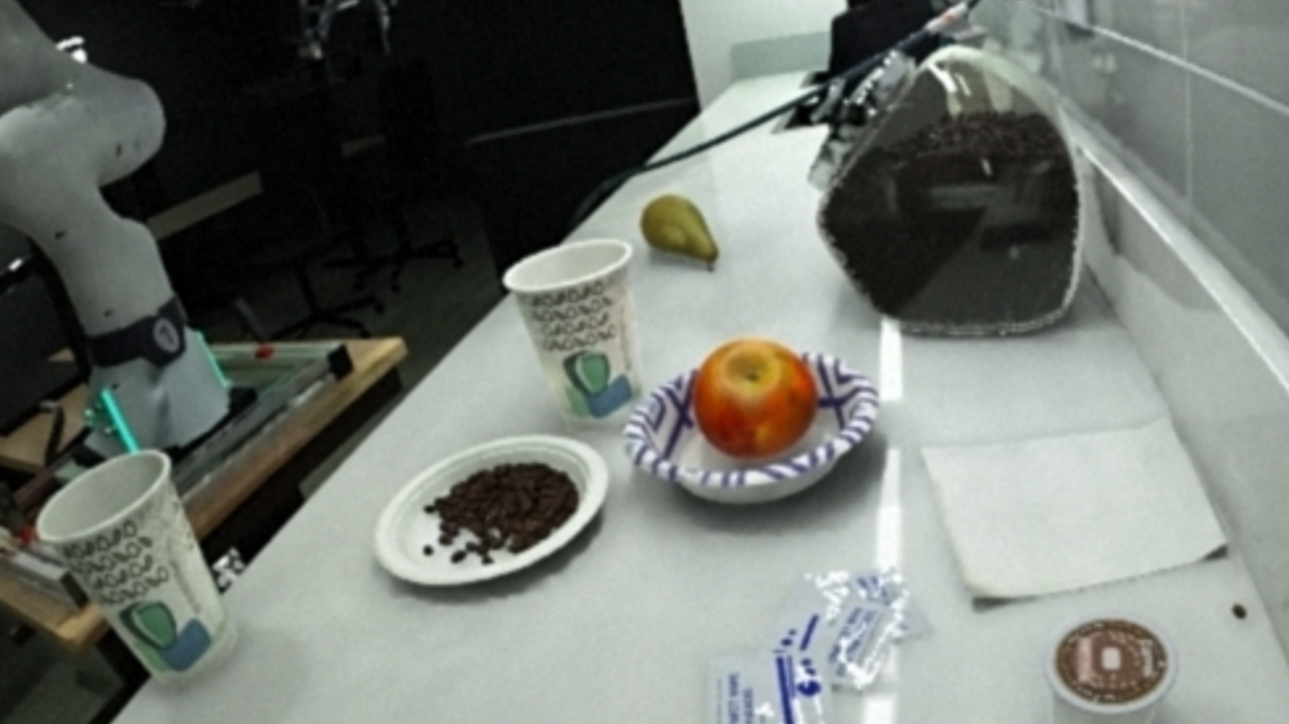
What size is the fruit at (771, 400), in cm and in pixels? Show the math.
Real span ≈ 7.4 cm
Edge pixels: (691, 400), (817, 400)
Apparent span = 817 − 691 = 126 px
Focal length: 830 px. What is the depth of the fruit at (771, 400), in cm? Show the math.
Depth = focal length × real span ÷ apparent span = 830 × 7.4 ÷ 126 = 48.7 cm
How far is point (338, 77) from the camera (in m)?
1.014
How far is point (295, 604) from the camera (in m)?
0.433
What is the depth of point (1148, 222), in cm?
46.5
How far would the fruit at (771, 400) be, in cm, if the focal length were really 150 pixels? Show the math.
Depth = focal length × real span ÷ apparent span = 150 × 7.4 ÷ 126 = 8.8 cm
